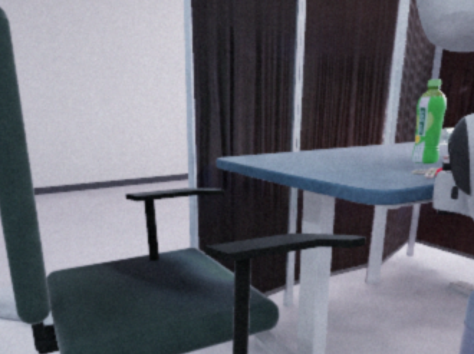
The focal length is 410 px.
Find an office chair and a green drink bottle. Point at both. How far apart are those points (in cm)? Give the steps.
Office chair: at (98, 341), depth ~ 75.3 cm
Green drink bottle: at (431, 111), depth ~ 104.0 cm
Offset in the image plane ~ 93.5 cm
Depth offset = 104.0 - 75.3 = 28.7 cm
Distance = sqrt(offset in the image plane**2 + depth offset**2) = sqrt(93.5**2 + 28.7**2) = 97.8 cm
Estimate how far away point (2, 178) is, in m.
0.61
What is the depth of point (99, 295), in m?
0.94
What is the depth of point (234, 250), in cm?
64.7
